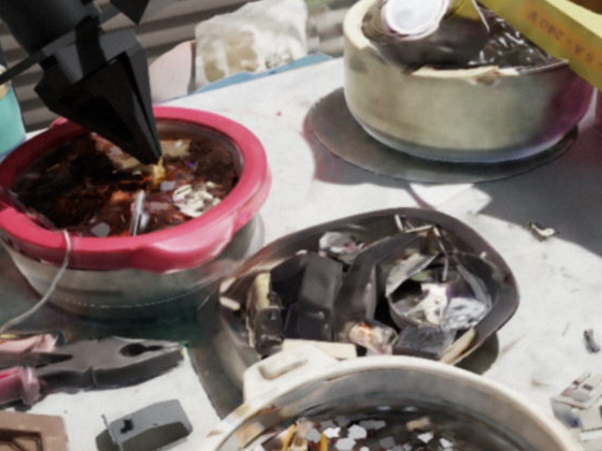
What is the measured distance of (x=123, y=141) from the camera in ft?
2.007

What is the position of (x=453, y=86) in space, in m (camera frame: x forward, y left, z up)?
(0.669, -0.122, 0.111)

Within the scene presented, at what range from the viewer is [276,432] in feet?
1.385

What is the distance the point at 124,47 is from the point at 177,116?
95 millimetres

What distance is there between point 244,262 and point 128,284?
0.260 ft

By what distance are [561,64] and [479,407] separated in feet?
1.142

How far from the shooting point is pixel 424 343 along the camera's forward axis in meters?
0.508

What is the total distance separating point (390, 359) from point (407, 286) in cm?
15.0

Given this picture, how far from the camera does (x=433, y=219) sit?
23.38 inches

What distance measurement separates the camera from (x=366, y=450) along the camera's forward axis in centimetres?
42.6

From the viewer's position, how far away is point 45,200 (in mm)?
600

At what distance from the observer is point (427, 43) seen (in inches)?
25.80

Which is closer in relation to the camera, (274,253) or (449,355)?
(449,355)

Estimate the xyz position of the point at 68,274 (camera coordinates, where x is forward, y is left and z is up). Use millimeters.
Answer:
(552, 145, -31)

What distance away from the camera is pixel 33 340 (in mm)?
553

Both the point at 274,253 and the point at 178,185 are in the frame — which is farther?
the point at 178,185
